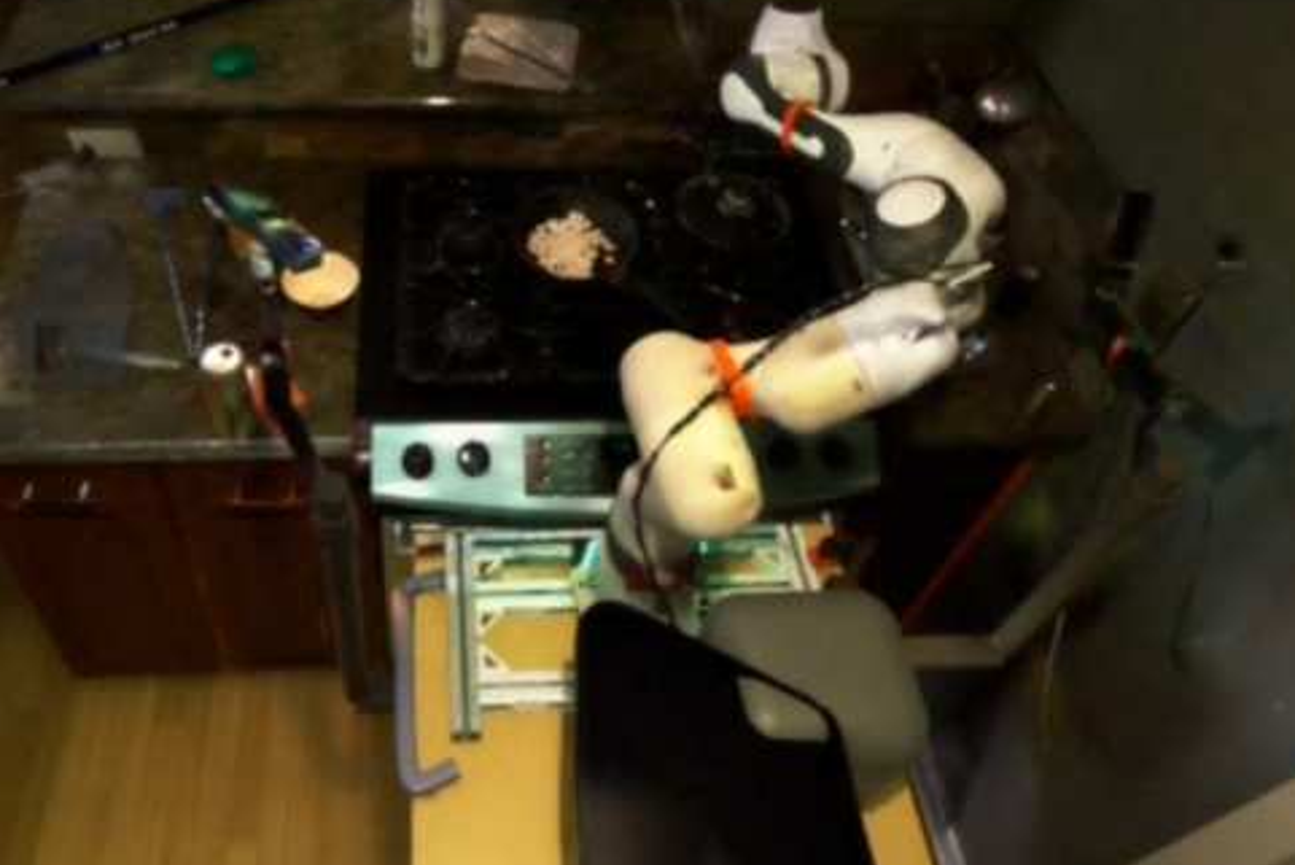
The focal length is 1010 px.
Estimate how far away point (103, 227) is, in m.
1.64
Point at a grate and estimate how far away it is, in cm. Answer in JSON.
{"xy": [553, 289], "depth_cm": 157.5}
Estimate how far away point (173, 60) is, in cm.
171.5
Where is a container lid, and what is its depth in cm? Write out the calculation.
Position in the image: (671, 758)
Opposite edges: (576, 822), (861, 809)
Span in pixels = sqrt((861 - 576)**2 + (822 - 809)**2) = 285 px
Physical span ~ 28.2 cm
Distance = focal length * physical span / span in pixels = 1010 * 28.2 / 285 = 99.9 cm
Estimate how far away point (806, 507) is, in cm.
162.6
